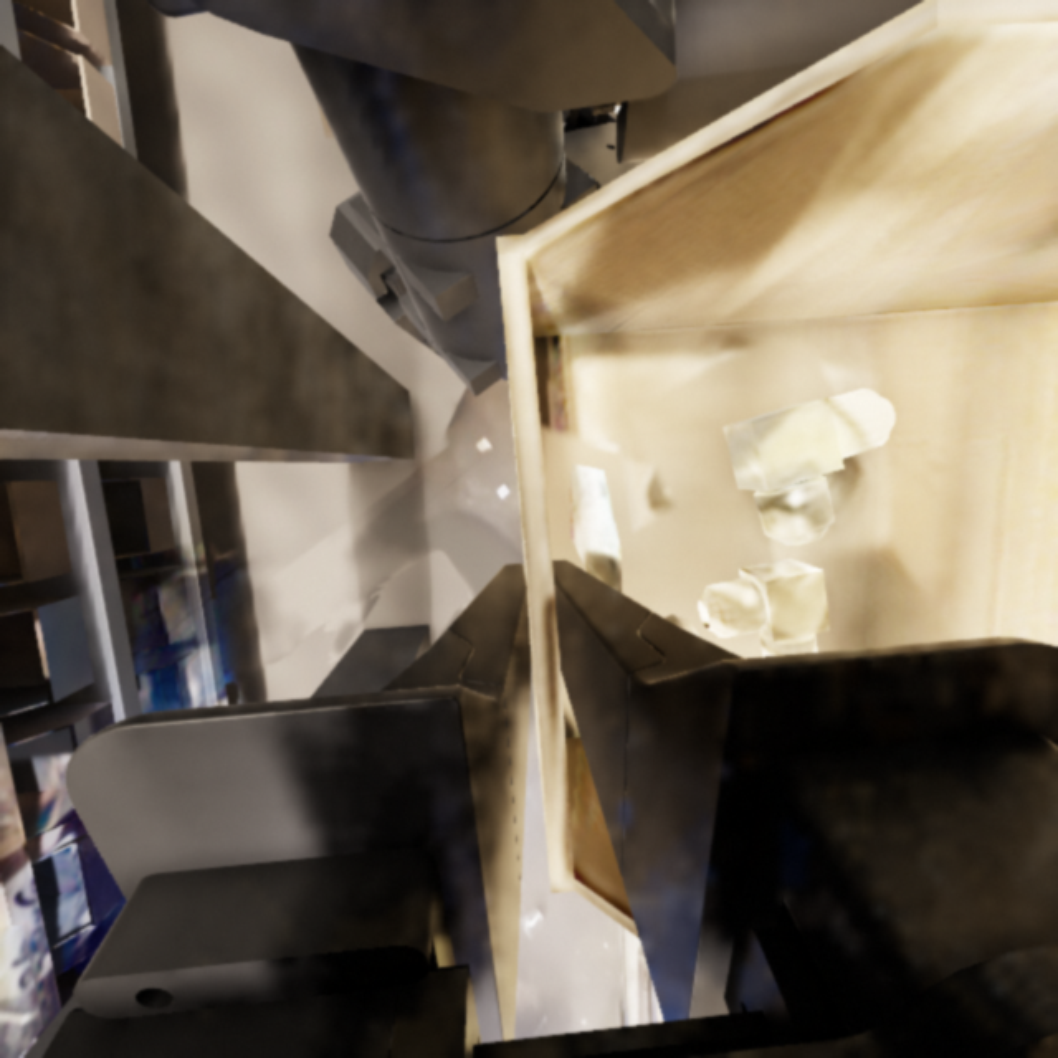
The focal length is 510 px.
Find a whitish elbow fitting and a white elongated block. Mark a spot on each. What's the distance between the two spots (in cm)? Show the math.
Whitish elbow fitting: at (850, 424), depth ≈ 13.5 cm
White elongated block: at (586, 503), depth ≈ 14.9 cm
Difference across the image ≈ 7.1 cm
Depth difference = 14.9 − 13.5 = 1.4 cm
Total distance = √(difference across the image² + depth difference²) = √(7.1² + 1.4²) = 7.2 cm
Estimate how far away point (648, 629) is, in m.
0.072
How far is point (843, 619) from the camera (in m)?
0.161
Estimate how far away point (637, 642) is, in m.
0.069
